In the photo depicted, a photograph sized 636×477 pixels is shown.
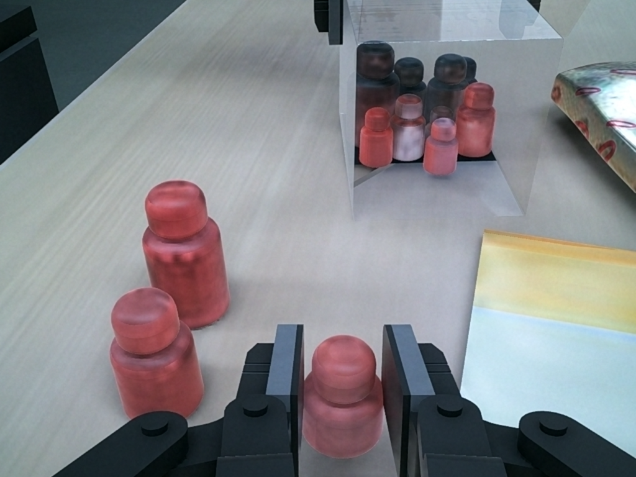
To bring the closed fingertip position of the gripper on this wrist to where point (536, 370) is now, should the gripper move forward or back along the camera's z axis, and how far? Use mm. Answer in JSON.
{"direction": "forward", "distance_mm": 51}

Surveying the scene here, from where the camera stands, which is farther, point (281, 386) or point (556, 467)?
point (281, 386)

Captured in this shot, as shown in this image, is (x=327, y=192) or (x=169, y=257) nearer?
(x=169, y=257)

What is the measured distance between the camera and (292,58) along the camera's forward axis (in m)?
0.45

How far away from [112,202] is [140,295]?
131 millimetres

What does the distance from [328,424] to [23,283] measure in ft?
0.53

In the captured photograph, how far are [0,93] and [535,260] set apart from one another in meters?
0.39

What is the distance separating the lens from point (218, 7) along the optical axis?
54.6cm

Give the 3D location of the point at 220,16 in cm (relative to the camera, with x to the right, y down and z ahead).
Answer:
(-8.0, -18.2, 52.7)

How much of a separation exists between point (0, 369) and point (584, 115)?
0.29m

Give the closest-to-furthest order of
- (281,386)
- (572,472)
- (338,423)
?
(572,472)
(281,386)
(338,423)

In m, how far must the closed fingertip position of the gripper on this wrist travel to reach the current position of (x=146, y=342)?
0.06

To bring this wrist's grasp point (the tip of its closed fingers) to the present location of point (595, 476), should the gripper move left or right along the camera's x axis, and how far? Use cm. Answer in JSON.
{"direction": "right", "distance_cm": 3.9}

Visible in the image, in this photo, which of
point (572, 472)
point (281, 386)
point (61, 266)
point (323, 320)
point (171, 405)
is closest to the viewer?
point (572, 472)

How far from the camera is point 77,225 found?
295mm

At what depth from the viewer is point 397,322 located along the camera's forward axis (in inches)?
9.54

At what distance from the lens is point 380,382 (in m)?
0.17

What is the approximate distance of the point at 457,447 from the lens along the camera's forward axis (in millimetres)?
113

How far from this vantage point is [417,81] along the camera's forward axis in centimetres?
34.3

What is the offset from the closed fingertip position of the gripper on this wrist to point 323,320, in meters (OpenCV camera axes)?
(-0.004, -0.002, 0.080)

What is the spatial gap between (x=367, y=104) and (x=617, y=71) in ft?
0.45

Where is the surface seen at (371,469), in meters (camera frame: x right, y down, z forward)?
(0.016, 0.069, 0.193)

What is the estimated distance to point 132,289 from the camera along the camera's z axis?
26.0 cm

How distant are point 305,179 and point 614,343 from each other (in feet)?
0.54

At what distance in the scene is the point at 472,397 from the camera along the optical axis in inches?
8.09

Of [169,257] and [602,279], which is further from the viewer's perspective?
[602,279]

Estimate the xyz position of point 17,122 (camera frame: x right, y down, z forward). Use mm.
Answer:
(-228, -88, 487)
